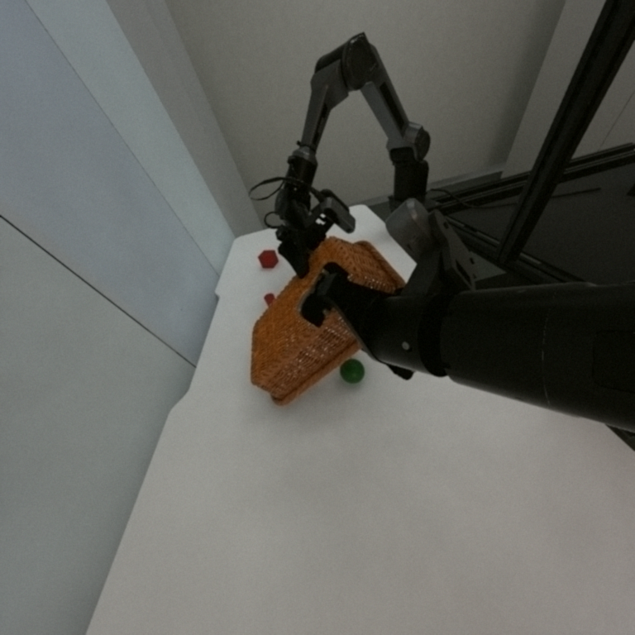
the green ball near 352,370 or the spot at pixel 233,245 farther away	The spot at pixel 233,245.
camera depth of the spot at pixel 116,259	15.3 inches.
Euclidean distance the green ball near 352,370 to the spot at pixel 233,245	34.7 inches.
